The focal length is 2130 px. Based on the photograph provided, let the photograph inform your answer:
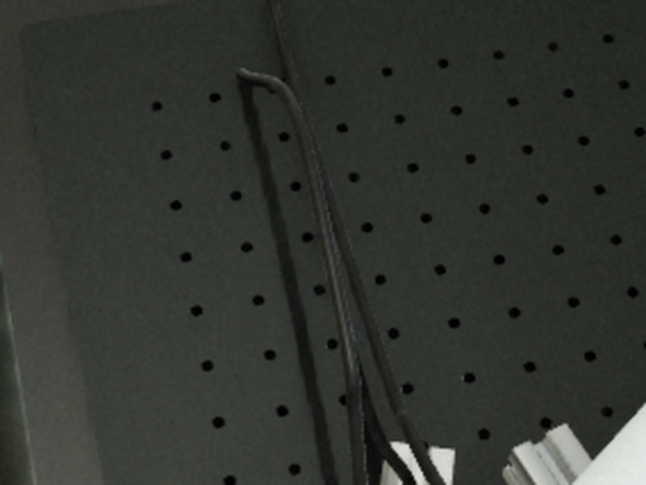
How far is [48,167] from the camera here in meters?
0.89

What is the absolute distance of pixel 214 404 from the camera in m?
0.84

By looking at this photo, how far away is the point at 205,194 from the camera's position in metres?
0.89

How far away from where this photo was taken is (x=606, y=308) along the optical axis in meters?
0.87

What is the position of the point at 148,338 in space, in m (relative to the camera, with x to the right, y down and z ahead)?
(-0.069, 0.038, 0.851)

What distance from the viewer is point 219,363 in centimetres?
84.7

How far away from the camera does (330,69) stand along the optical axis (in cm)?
92.5

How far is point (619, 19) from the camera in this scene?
948 mm

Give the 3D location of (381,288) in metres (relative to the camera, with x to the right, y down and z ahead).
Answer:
(0.024, 0.019, 0.869)

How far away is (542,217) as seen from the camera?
0.89 meters

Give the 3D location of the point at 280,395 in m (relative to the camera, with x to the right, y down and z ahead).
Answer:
(-0.017, 0.060, 0.841)

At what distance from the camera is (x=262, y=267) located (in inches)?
34.30
